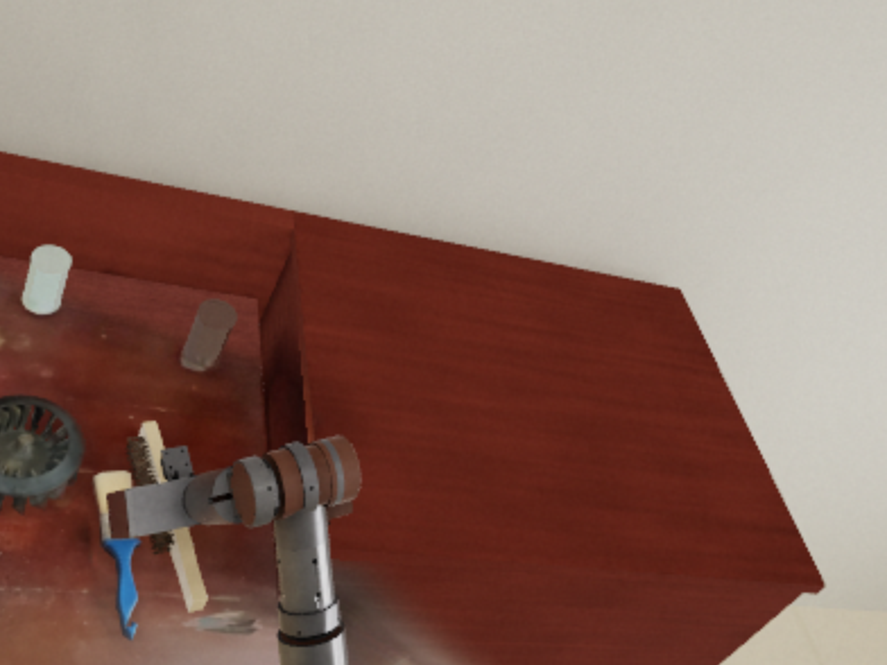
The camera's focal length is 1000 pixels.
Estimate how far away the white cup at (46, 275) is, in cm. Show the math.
Actual size ≈ 9.2 cm
Endpoints: (37, 314), (54, 247)
Apparent size = √((54 - 37)² + (314 - 247)²) = 69 px
Depth = focal length · actual size / apparent size = 1000 · 9.2 / 69 = 133.3 cm
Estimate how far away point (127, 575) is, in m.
1.088
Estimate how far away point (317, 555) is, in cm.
83.7
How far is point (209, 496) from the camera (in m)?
0.855
